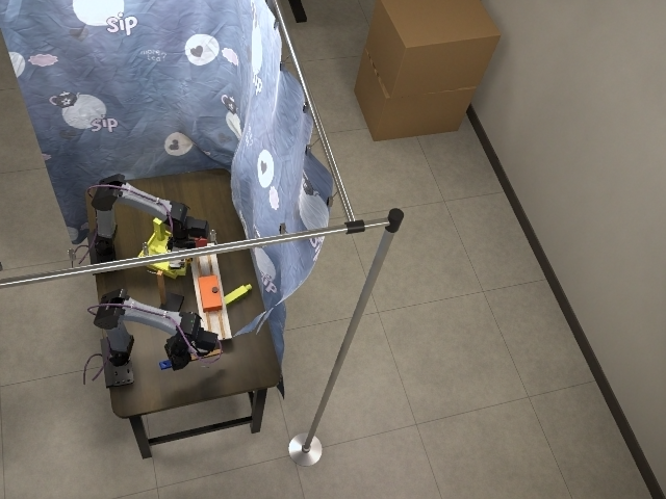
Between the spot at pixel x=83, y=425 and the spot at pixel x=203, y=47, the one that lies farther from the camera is the spot at pixel x=83, y=425.
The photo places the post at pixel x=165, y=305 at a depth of two hundred fifty-eight centimetres.
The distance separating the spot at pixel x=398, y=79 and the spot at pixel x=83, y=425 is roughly two hundred thirty-one centimetres.
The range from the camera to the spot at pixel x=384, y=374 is three hundred thirty-nine centimetres.
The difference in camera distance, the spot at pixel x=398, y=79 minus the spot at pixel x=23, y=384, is sixty centimetres.
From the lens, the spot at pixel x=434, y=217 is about three hundred ninety-three centimetres away.
